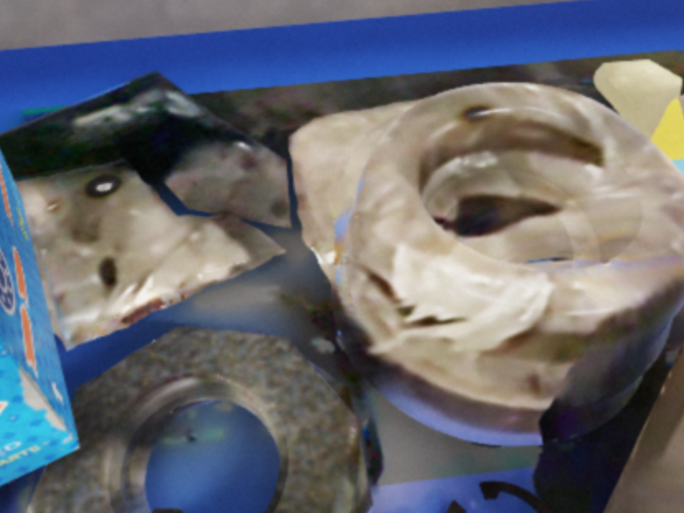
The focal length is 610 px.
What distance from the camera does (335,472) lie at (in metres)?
0.22

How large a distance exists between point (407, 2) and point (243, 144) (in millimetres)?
270

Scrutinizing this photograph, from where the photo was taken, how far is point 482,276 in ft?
0.67

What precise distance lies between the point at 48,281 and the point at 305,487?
0.16 m

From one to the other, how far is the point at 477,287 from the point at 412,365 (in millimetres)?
48

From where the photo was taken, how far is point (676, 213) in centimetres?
22.4

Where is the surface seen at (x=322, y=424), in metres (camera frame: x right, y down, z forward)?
(-0.008, 0.062, 0.231)

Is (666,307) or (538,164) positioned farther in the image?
(538,164)

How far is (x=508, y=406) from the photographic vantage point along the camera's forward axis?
22.8 centimetres

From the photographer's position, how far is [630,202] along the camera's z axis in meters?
0.24

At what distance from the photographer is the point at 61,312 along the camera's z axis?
10.66 inches

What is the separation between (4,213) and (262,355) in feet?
0.36

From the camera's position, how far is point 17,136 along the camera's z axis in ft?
1.13

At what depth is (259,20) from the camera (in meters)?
0.52

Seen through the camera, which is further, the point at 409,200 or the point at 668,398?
the point at 409,200

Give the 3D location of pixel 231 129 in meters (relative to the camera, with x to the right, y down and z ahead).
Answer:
(-0.066, -0.076, 0.356)

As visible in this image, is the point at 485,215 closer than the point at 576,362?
No
